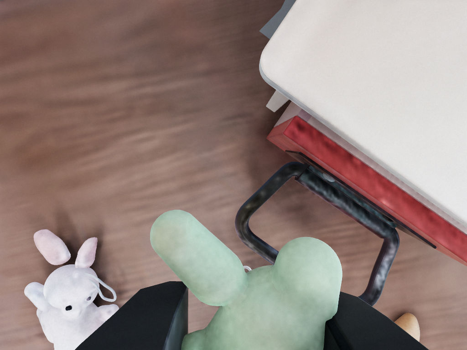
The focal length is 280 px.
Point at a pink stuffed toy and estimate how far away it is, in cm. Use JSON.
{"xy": [59, 310], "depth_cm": 19.4}
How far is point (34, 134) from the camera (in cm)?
20.6
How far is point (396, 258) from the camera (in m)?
0.21
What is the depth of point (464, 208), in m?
0.10
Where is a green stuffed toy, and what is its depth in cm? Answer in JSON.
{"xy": [252, 318], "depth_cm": 5.8}
